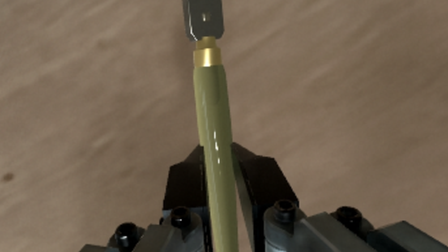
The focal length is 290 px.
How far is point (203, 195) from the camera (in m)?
0.083
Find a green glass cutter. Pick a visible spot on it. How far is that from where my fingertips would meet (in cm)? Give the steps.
Where the fingertips would meet: at (216, 147), depth ≈ 13.8 cm
Green glass cutter: at (212, 135), depth ≈ 12.4 cm
Ahead = object depth - fingertip depth = 12.4 - 13.8 = -1.4 cm
Right of the fingertips ≈ -0.3 cm
Down from the fingertips ≈ -0.6 cm
Straight-line distance = √(ahead² + right² + down²) = √((-1.4)² + (-0.3)² + (-0.6)²) = 1.6 cm
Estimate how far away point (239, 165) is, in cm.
9.8
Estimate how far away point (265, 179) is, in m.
0.088
